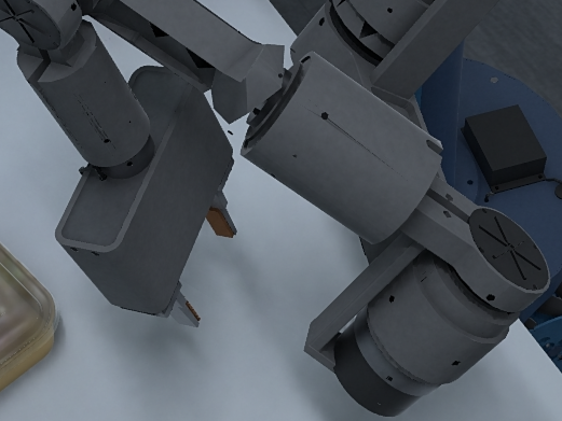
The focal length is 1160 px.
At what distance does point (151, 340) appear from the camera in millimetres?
933

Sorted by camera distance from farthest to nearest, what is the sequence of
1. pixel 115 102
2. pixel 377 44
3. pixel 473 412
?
pixel 473 412 → pixel 377 44 → pixel 115 102

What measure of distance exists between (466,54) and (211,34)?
163.3 centimetres

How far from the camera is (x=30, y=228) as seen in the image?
1.005m

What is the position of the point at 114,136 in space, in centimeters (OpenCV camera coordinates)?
(-9.6, -4.3, 67.8)

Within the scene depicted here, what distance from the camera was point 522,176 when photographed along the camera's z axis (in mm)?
1679

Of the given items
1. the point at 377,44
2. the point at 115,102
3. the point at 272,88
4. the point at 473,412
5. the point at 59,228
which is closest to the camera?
the point at 272,88

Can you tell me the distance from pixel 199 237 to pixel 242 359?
125 mm

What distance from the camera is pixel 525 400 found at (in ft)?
2.910

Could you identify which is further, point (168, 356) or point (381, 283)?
point (168, 356)

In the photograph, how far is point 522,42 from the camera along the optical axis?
2.213 meters

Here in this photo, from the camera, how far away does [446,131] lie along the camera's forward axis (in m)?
1.515

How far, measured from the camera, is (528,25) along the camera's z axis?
224.0cm

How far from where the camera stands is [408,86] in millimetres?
821

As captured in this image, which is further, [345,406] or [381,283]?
[345,406]

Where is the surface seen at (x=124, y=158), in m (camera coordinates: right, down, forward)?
(-0.093, -0.031, 0.695)

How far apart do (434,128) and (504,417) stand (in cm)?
66.4

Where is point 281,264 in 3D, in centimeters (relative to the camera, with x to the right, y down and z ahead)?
(0.0, 4.5, 97.2)

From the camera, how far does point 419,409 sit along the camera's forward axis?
2.908 ft

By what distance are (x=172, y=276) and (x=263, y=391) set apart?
18.3cm

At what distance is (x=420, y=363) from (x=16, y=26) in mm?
302

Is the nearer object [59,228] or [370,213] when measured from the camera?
[370,213]

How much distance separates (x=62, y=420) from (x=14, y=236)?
0.606ft
